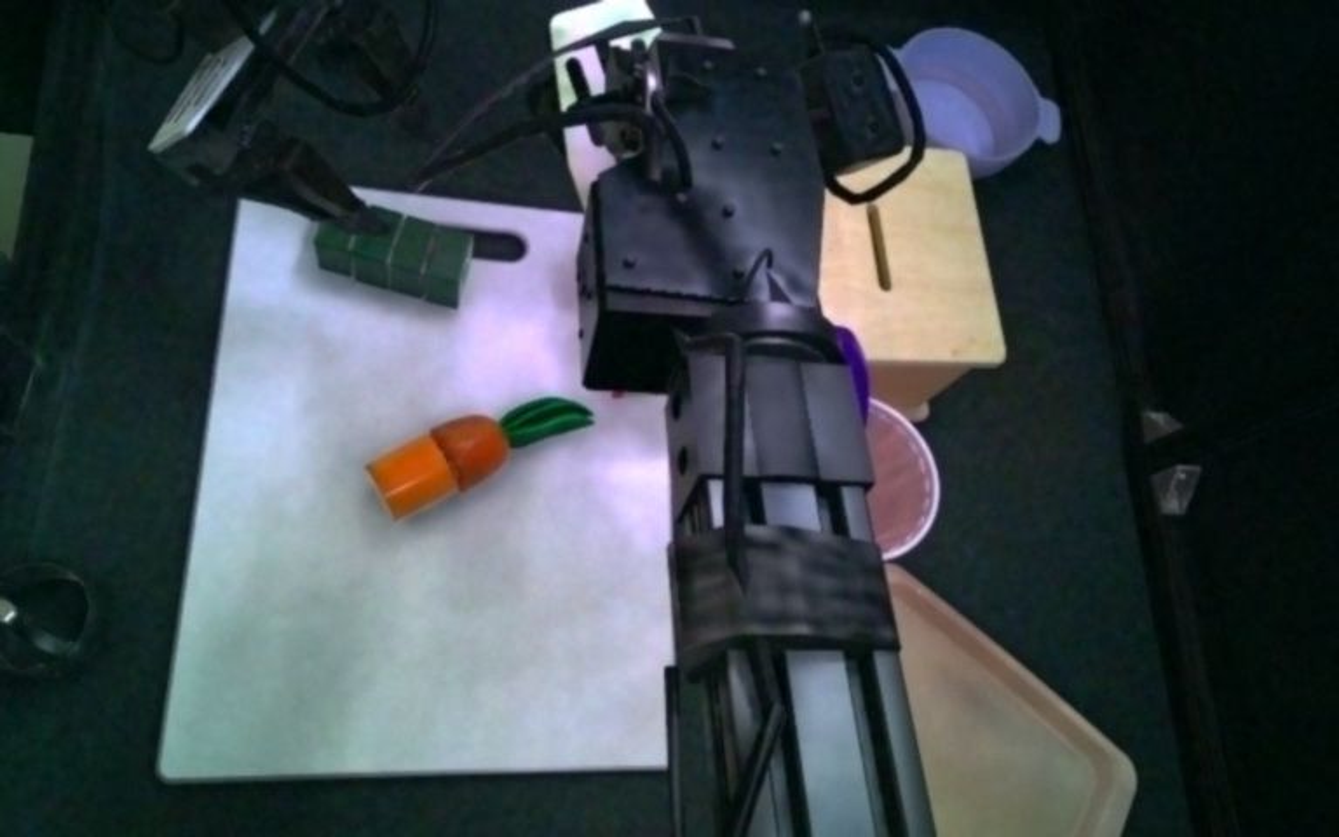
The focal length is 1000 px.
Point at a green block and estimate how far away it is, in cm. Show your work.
Position in the image: (417, 258)
Opposite edges: (403, 294), (420, 218)
Size in the image = √((420 - 403)² + (294 - 218)²) = 78 px
Real size ≈ 4.9 cm
Depth = focal length · real size / size in the image = 1000 · 4.9 / 78 = 62.8 cm
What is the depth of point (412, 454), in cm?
56.1
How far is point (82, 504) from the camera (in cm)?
55.4
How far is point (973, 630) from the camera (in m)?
0.64
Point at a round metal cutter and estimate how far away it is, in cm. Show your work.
Position in the image: (82, 646)
Opposite edges: (54, 564), (54, 676)
Size in the image = 676 - 564 = 112 px
Real size ≈ 5.7 cm
Depth = focal length · real size / size in the image = 1000 · 5.7 / 112 = 50.9 cm
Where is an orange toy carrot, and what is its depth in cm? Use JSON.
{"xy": [485, 436], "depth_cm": 57.4}
